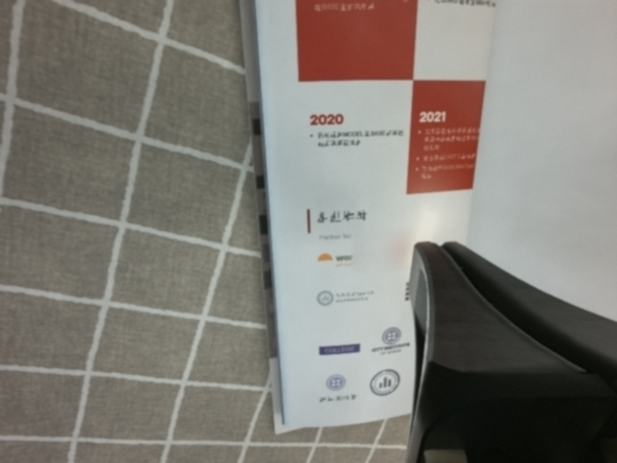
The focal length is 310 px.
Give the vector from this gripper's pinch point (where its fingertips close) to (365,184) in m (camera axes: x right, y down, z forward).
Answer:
(-0.022, -0.032, 0.021)

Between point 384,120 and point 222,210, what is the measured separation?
0.082 meters

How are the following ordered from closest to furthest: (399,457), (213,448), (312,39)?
(312,39) < (213,448) < (399,457)

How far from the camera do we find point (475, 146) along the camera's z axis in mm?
145

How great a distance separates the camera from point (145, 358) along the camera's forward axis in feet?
0.515

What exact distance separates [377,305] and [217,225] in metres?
0.087

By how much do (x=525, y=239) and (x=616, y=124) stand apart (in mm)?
59

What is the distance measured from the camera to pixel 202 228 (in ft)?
0.480

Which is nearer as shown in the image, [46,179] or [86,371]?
[46,179]

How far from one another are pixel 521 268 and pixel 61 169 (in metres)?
0.214

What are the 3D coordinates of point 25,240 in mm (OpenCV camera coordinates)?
(-117, 4, 130)

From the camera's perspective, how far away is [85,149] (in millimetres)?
126

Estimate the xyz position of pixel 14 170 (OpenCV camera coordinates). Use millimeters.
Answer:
(-114, -24, 122)

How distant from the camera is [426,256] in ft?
0.327

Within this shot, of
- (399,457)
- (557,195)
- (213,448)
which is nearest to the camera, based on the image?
(557,195)

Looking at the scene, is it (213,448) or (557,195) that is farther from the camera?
(213,448)

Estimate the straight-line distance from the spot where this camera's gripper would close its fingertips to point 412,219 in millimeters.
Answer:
35

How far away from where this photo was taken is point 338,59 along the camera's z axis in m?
0.123

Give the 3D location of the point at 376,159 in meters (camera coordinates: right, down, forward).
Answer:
(0.029, -0.031, 0.136)

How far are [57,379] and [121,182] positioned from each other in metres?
0.101

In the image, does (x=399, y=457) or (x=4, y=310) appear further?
(x=399, y=457)

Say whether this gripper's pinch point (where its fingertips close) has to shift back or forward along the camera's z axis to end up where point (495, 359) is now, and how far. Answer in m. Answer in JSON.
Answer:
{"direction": "back", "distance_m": 0.065}

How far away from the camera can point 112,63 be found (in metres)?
0.121

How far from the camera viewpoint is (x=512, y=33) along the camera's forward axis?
131 mm

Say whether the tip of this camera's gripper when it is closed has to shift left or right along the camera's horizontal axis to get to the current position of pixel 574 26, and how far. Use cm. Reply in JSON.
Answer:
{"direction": "right", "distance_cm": 6.1}

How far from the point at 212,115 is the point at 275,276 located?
7.8 centimetres

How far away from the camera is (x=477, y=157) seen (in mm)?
147
